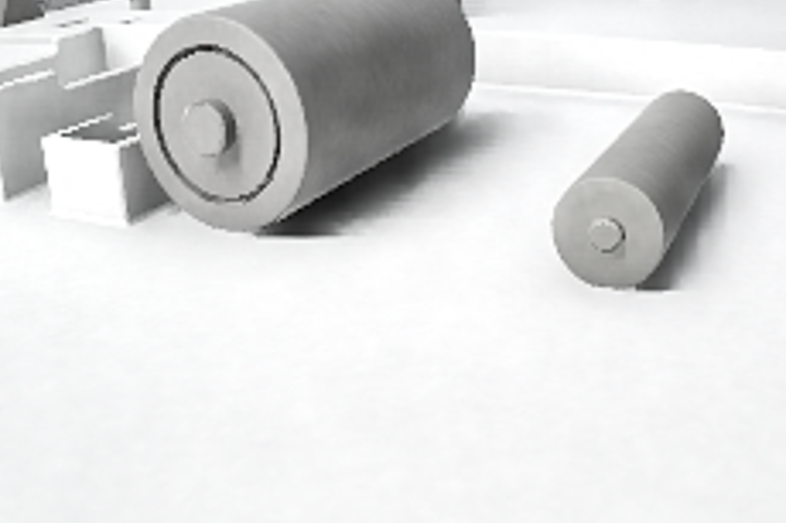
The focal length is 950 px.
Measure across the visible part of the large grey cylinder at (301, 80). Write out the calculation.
True span ≈ 3.1 cm
Opposite edges: (255, 0), (356, 174)
Apparent span = √((356 − 255)² + (174 − 0)²) = 201 px
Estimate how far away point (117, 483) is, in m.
0.080
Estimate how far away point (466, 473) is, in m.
0.081
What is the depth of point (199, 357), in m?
0.103
